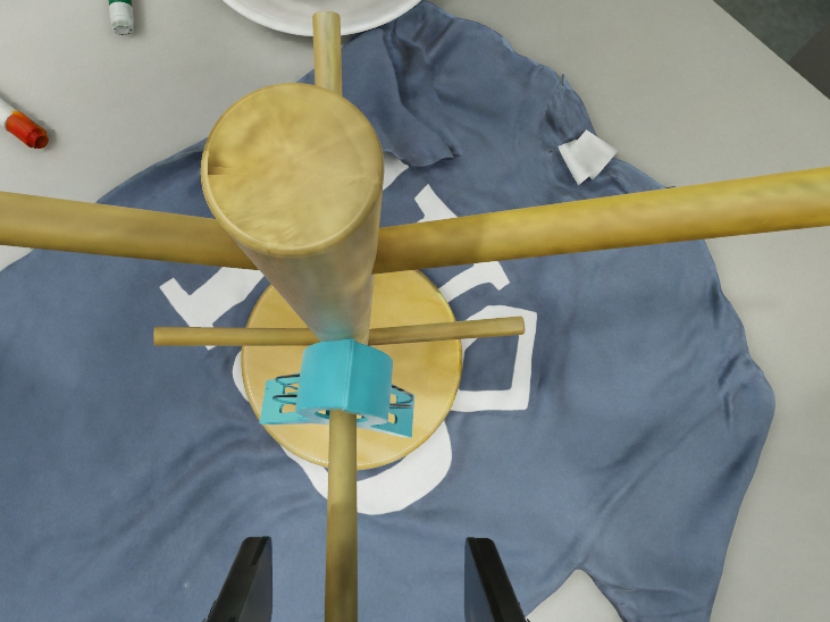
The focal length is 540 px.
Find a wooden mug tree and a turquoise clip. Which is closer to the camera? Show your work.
Wooden mug tree: pixel (327, 176), depth ≈ 6.6 cm
Turquoise clip: pixel (332, 376), depth ≈ 17.1 cm
Compare the depths: 6.6 < 17.1
Closer to the camera: wooden mug tree
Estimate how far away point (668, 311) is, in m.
0.418
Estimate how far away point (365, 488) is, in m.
0.389
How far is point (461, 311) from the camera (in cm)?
41.6
